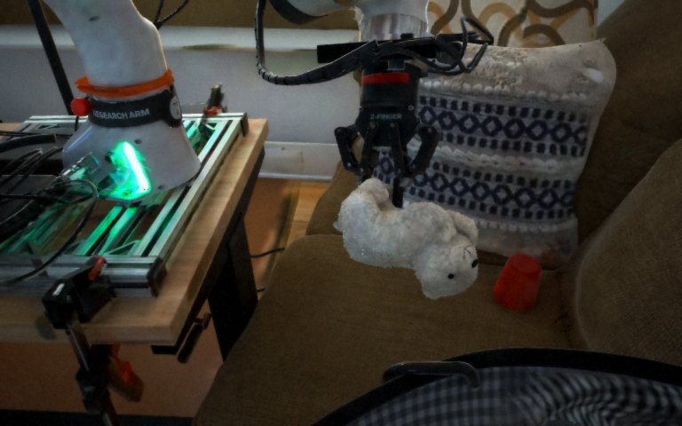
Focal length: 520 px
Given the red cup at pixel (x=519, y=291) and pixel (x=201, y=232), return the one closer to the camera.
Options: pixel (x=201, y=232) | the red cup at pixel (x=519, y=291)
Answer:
pixel (x=201, y=232)
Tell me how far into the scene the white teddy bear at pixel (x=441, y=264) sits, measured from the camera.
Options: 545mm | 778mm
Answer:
545mm
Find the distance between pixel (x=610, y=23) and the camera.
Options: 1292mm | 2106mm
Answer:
1292mm
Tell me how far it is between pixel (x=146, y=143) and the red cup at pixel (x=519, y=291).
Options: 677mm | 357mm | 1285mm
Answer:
677mm
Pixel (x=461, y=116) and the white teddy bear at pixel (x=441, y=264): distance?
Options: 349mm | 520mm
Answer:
520mm
